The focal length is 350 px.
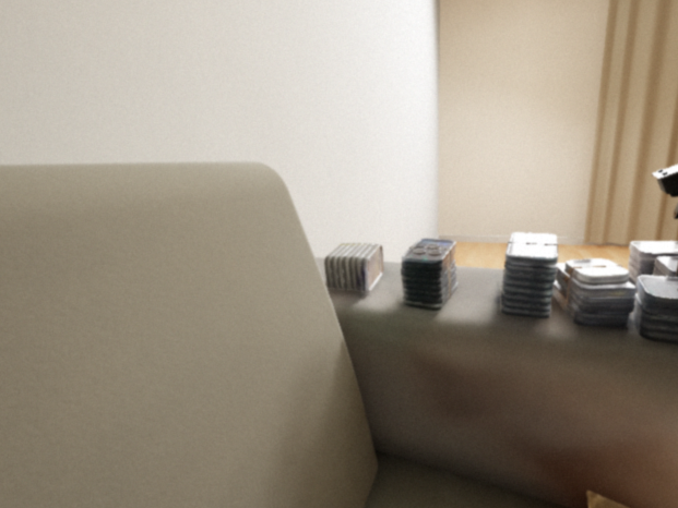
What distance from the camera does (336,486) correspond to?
0.383 metres

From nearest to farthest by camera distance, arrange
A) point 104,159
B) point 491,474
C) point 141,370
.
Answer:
1. point 141,370
2. point 491,474
3. point 104,159

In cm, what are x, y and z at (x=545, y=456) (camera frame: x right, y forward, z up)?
(24.8, 42.5, -24.4)

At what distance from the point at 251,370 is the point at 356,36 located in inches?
57.48

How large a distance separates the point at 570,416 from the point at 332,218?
951 millimetres

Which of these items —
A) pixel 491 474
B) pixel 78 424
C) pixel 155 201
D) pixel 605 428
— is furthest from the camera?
pixel 491 474

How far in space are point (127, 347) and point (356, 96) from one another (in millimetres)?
1399

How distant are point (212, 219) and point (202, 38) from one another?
542mm

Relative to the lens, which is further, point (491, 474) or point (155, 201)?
point (491, 474)

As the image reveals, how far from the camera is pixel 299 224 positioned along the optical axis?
437mm

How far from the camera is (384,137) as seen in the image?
5.913 ft

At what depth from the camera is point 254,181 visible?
385 millimetres

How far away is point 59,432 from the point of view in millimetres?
179

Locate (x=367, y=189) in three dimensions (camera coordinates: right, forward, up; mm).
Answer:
(126, 1584, 296)

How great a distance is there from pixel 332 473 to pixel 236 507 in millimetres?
147

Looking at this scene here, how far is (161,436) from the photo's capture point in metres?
0.223

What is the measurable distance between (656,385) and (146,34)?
820mm

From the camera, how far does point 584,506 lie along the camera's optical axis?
0.427m

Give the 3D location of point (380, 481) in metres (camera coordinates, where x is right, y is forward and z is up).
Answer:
(0.057, 0.485, -0.315)

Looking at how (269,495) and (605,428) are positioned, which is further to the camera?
(605,428)

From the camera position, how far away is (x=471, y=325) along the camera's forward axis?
16.62 inches

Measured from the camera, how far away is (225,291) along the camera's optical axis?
302mm
